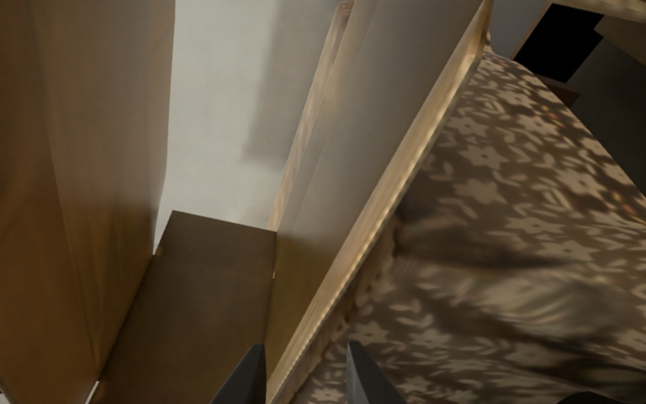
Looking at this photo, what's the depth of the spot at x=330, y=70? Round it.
about 57 centimeters
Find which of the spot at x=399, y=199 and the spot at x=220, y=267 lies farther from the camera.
the spot at x=220, y=267
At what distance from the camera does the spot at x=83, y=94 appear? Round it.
about 27 centimeters
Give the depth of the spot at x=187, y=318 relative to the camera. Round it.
about 58 centimeters
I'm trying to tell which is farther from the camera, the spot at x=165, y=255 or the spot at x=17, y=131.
the spot at x=165, y=255
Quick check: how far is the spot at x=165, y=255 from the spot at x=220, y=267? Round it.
about 9 centimeters
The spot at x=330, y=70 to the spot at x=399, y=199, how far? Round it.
about 47 centimeters
